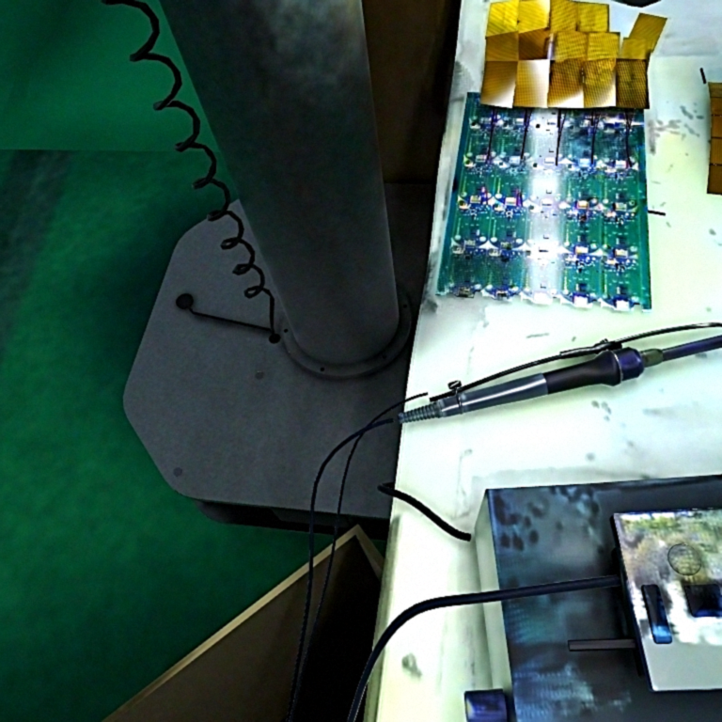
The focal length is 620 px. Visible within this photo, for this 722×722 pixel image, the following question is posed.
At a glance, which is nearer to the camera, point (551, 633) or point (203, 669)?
point (551, 633)

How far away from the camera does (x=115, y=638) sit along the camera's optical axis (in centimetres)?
111.1

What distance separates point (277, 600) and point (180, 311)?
1.848 ft

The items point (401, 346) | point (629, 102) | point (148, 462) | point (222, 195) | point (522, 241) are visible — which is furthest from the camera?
point (222, 195)

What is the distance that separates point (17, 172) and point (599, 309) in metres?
1.85

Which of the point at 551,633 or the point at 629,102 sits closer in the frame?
the point at 551,633

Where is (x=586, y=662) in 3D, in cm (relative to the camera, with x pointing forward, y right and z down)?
(25.2, 9.1, 12.2)

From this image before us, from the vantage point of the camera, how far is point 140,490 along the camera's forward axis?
4.093 feet

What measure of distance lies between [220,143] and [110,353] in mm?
978

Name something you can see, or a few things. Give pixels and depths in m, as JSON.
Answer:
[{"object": "black soldering iron", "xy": [608, 368], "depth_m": 0.371}, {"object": "black hose", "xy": [590, 582], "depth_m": 0.247}, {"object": "black cord", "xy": [290, 706], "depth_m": 0.420}, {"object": "green circuit board", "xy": [629, 244], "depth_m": 0.434}]

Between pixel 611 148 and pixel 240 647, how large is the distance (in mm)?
532

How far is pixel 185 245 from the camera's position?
3.417 ft

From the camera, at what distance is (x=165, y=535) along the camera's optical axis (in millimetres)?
1195

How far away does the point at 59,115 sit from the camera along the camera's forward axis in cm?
189.0

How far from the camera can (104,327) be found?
1464 millimetres

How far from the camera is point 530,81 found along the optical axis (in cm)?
52.0

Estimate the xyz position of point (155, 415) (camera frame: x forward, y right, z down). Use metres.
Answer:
(0.886, -0.294, 0.077)

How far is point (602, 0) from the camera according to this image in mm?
580
